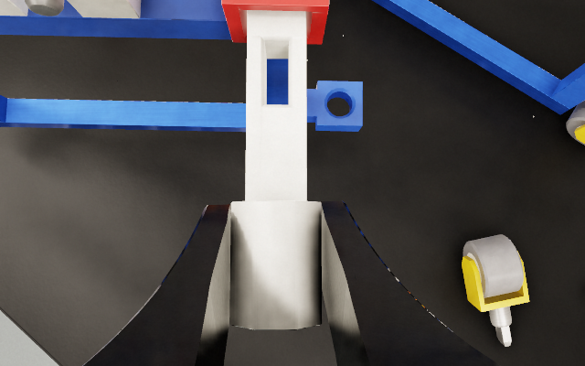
farther-by the point at x=24, y=223 vs the caster wheel seen at x=491, y=283	5.1 centimetres
the point at x=100, y=169 z-depth	39.2 centimetres
the point at x=555, y=99 / the caster wheel seen at x=491, y=283 distance	14.3 centimetres
nearer the camera, the point at x=351, y=121 or the point at x=271, y=59	the point at x=271, y=59
distance camera to the point at x=448, y=228	38.0 centimetres
distance from camera to the point at x=555, y=99	36.6 centimetres
measured distance the point at x=24, y=223 to the point at x=100, y=169	6.9 centimetres
